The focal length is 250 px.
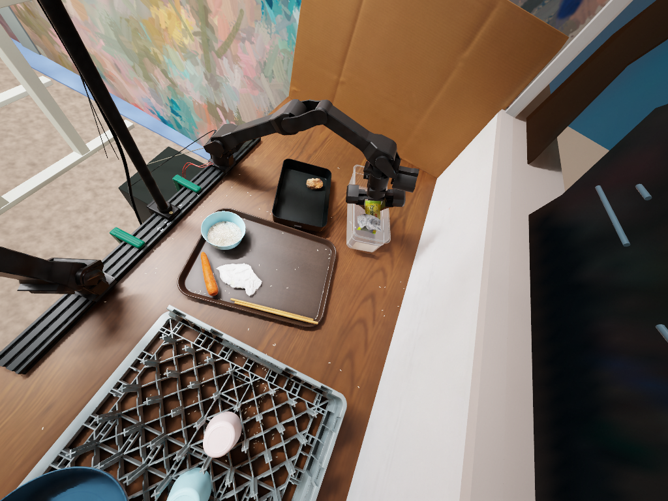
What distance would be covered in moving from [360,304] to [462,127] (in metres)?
0.806

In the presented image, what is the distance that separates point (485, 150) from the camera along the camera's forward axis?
2.752 ft

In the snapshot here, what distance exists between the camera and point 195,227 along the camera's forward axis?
757 millimetres

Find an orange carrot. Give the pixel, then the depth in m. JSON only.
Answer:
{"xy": [211, 291], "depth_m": 0.658}

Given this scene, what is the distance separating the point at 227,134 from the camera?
715 mm

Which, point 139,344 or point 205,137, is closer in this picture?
point 139,344

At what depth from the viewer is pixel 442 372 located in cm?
49.1

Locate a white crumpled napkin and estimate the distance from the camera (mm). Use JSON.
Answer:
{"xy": [246, 277], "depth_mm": 714}

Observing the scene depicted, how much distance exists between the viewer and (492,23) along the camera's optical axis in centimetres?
73.9

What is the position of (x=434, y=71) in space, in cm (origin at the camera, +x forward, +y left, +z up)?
(87.9, -35.5, 63.0)

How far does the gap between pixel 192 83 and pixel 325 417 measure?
1.760 m

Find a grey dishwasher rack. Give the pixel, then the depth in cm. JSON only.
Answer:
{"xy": [314, 461], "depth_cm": 57.7}

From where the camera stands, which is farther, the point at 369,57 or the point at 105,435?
the point at 369,57

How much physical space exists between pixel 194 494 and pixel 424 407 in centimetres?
44.1

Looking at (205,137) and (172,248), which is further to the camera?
(205,137)

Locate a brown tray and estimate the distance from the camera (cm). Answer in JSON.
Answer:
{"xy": [278, 258], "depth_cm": 78.4}

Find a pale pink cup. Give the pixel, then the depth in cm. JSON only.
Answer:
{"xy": [220, 425], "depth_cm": 48.8}

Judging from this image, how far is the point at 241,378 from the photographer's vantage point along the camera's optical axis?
2.037 ft

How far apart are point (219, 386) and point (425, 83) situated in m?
1.165

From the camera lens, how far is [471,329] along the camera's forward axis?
1.564 ft

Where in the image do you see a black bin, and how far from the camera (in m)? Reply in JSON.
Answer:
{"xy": [291, 196], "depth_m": 0.905}

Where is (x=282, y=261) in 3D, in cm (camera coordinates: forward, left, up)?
(78.2, 16.2, -3.6)

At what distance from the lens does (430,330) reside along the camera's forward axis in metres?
0.605
